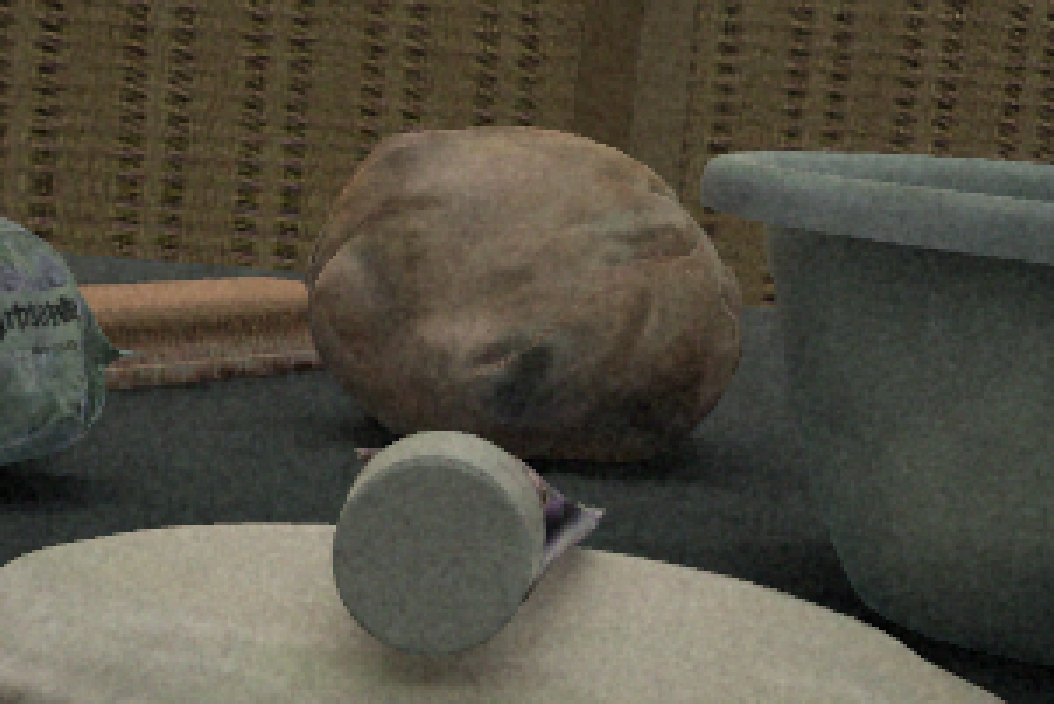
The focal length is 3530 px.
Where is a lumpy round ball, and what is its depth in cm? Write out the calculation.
Pixel: (541, 299)
Edges: (305, 282), (742, 301)
Size in the image = √((742 - 305)² + (301 - 282)²) = 437 px
Physical size ≈ 12.5 cm
Distance from the camera = focal length × physical size / size in the image = 3530 × 12.5 / 437 = 101.0 cm
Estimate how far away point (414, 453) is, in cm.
57.7
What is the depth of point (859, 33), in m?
1.99
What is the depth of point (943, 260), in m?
0.70
